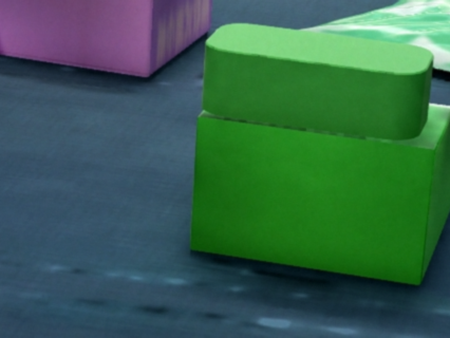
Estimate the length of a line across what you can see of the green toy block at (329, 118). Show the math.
Real size ≈ 6.3 cm
Opposite edges: (310, 268), (340, 35)
Size in the image = √((340 − 310)² + (268 − 35)²) = 235 px
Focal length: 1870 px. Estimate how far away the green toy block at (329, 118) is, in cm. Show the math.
Distance from the camera = focal length × real size / size in the image = 1870 × 6.3 / 235 = 50.1 cm
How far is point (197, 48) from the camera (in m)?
0.686
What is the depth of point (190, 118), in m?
0.610
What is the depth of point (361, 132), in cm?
48.5
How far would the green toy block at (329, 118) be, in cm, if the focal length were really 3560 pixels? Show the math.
Distance from the camera = focal length × real size / size in the image = 3560 × 6.3 / 235 = 95.4 cm
